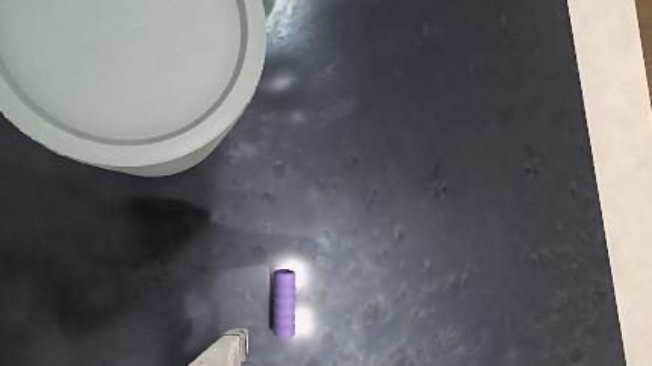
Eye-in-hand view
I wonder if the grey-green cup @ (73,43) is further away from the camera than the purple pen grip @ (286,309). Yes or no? no
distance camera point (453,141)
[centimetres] 26.3cm
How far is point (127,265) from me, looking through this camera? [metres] 0.187m
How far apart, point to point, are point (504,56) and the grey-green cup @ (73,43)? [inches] 10.3in
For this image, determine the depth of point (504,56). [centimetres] 27.8cm
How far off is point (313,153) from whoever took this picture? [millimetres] 228mm
